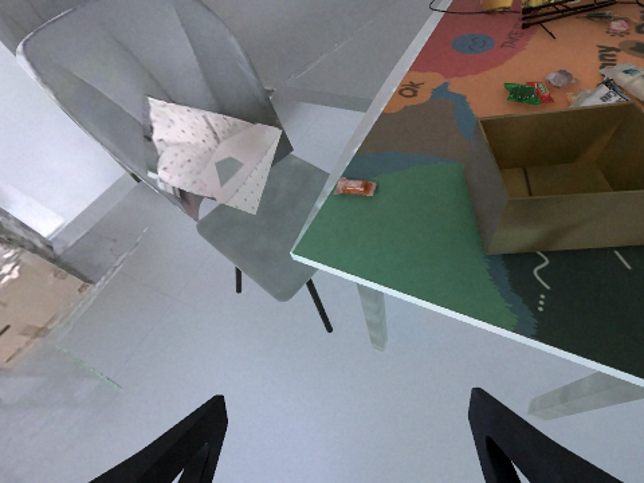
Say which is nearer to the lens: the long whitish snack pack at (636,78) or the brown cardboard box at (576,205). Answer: brown cardboard box
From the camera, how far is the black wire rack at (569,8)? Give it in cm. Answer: 65.1
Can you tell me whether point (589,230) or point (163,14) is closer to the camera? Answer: point (589,230)
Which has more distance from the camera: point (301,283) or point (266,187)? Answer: point (266,187)
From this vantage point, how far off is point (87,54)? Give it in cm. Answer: 73.9
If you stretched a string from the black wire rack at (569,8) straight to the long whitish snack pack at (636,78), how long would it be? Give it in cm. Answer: 30.9
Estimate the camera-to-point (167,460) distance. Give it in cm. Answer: 8.4
